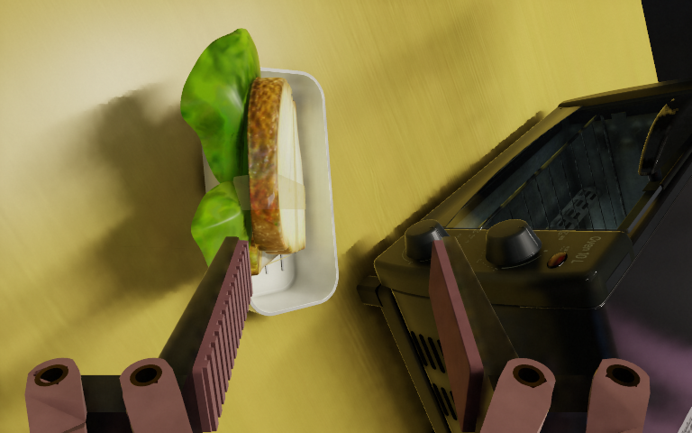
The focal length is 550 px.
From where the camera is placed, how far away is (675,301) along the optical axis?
0.382m

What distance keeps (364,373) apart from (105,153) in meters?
0.272

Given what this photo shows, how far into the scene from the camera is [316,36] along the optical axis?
436mm

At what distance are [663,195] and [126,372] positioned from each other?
0.377m

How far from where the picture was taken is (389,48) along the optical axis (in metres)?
0.490

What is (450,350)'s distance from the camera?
13.8cm

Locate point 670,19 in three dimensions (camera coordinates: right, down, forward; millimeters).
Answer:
(658, -399, 1104)

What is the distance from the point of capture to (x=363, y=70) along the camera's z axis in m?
0.469

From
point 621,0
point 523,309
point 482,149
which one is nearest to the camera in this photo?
point 523,309

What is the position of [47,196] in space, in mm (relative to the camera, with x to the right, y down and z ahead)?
(-169, -11, 309)

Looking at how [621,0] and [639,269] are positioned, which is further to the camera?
[621,0]

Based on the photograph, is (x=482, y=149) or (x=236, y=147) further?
(x=482, y=149)

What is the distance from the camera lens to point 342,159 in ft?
1.486

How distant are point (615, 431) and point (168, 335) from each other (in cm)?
30.8

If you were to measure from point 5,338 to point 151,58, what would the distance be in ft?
0.609

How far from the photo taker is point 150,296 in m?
0.347

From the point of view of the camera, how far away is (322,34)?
0.440m
